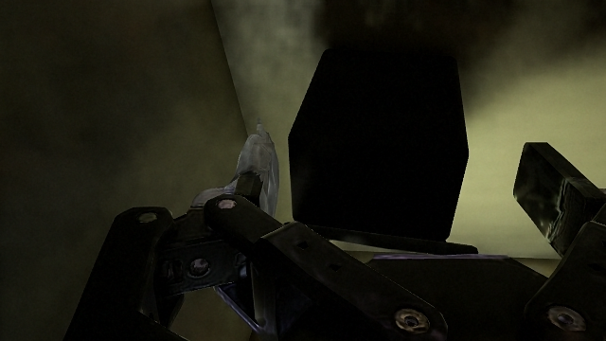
Between the black block at column 398, row 194 and the point at column 421, row 249, the lens is nearest to the point at column 421, row 249.
Between the point at column 176, row 222 and the point at column 536, row 136, the lens is nearest to the point at column 176, row 222.
Between the point at column 486, row 335 and the point at column 252, row 215, the lens is nearest to the point at column 486, row 335.
